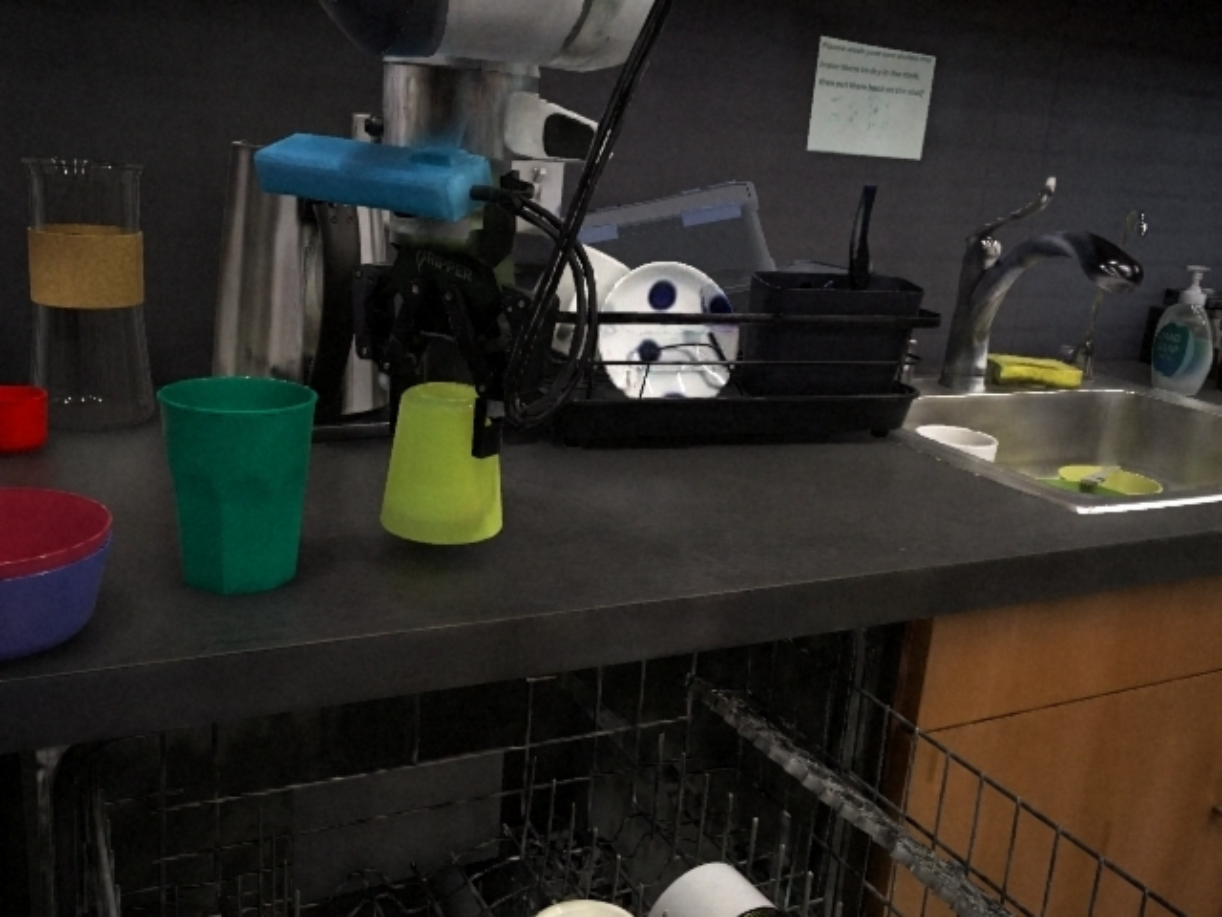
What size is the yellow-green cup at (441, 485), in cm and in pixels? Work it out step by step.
True size: about 10.2 cm
Edge pixels: (441, 382), (441, 544)
Size in pixels = 544 - 382 = 162 px
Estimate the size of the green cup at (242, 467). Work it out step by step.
True size: about 13.3 cm
Edge pixels: (234, 376), (255, 592)
Size in pixels = sqrt((255 - 234)^2 + (592 - 376)^2) = 217 px
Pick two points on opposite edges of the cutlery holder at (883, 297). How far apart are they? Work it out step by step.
True size: about 16.7 cm
Edge pixels: (748, 292), (923, 295)
Size in pixels = sqrt((923 - 748)^2 + (295 - 292)^2) = 175 px
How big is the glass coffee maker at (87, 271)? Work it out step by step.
True size: about 21.5 cm
Edge pixels: (82, 158), (94, 429)
Size in pixels = sqrt((94 - 82)^2 + (429 - 158)^2) = 271 px
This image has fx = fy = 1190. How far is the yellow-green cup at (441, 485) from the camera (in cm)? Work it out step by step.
Distance from the camera = focal length * true size / size in pixels = 1190 * 10.2 / 162 = 74.9 cm
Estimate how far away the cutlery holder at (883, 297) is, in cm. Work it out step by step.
Distance from the camera = focal length * true size / size in pixels = 1190 * 16.7 / 175 = 113.6 cm
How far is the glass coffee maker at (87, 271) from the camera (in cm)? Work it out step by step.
Distance from the camera = focal length * true size / size in pixels = 1190 * 21.5 / 271 = 94.4 cm
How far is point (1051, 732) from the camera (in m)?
0.973
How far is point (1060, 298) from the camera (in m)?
1.671
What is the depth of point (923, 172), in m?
1.497
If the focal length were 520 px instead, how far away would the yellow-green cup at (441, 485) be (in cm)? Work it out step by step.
Distance from the camera = focal length * true size / size in pixels = 520 * 10.2 / 162 = 32.7 cm
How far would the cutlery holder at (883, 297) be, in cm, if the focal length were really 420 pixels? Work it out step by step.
Distance from the camera = focal length * true size / size in pixels = 420 * 16.7 / 175 = 40.1 cm
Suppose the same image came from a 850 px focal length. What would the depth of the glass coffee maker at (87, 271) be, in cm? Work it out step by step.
Distance from the camera = focal length * true size / size in pixels = 850 * 21.5 / 271 = 67.4 cm
